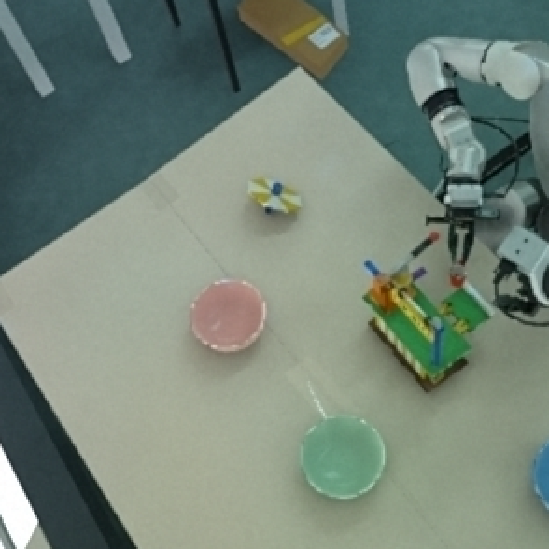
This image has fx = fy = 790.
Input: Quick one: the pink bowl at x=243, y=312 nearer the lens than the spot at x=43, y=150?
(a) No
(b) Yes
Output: (b)
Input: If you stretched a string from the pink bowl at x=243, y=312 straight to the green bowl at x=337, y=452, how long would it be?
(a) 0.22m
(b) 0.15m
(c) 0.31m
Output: (c)
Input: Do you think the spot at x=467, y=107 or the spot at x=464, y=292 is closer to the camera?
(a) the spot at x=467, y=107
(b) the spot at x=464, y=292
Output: (b)
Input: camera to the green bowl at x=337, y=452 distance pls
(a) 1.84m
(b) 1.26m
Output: (b)
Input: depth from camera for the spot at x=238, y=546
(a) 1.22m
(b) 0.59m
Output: (a)
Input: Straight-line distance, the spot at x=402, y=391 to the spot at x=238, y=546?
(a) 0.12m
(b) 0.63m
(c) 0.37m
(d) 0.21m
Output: (c)
